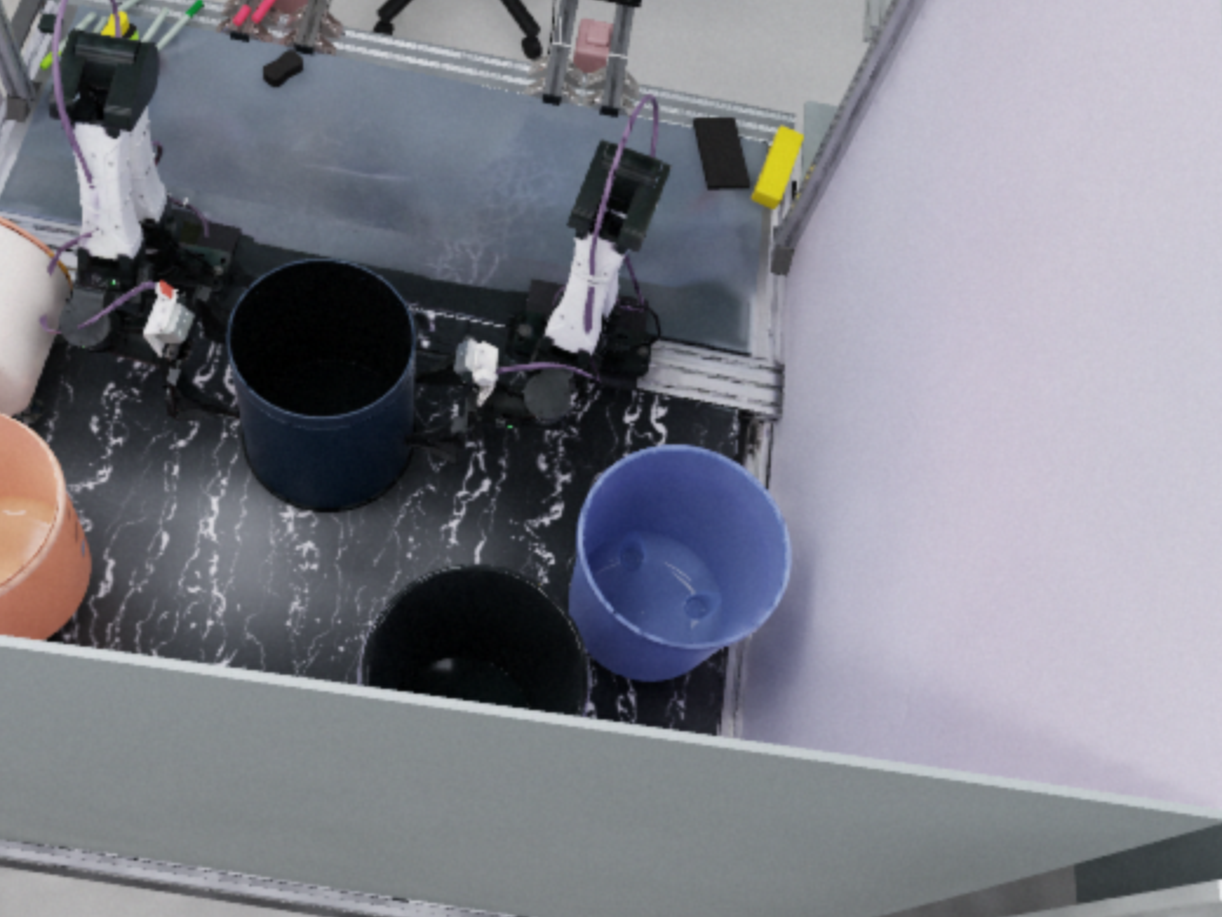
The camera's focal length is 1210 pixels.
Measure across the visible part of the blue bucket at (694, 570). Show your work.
Real span ≈ 25.0 cm
Opposite edges: (622, 458), (718, 650)
Span in the image = sqrt((718 - 622)^2 + (650 - 458)^2) = 215 px
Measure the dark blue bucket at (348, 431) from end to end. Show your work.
Real span ≈ 33.6 cm
Opposite edges: (320, 259), (320, 512)
Span in the image = 512 - 259 = 253 px
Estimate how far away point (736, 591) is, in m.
1.539
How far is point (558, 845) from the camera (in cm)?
95.8
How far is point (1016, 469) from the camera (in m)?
0.990
